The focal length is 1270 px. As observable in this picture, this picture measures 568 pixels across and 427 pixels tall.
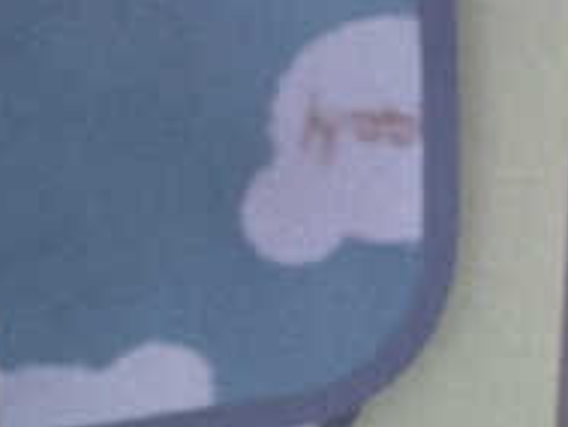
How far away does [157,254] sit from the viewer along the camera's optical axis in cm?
26.9

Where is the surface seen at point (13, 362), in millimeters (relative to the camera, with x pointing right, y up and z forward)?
(-56, -31, 266)

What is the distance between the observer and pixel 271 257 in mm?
276

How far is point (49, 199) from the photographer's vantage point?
25.9 centimetres

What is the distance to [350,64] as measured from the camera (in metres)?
0.269

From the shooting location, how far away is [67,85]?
254 mm

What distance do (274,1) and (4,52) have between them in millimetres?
56

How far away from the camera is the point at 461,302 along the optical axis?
1.001 feet

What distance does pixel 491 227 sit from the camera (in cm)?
30.2

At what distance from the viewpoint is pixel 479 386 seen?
1.026ft

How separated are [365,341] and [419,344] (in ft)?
0.044

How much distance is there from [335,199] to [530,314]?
6.6cm

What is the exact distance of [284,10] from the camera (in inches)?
10.32

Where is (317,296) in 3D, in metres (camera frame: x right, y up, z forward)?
(0.007, -0.018, 0.282)

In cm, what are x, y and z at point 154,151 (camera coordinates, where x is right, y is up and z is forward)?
(-2.7, 1.3, 26.2)

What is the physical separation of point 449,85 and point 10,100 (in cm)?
9.4
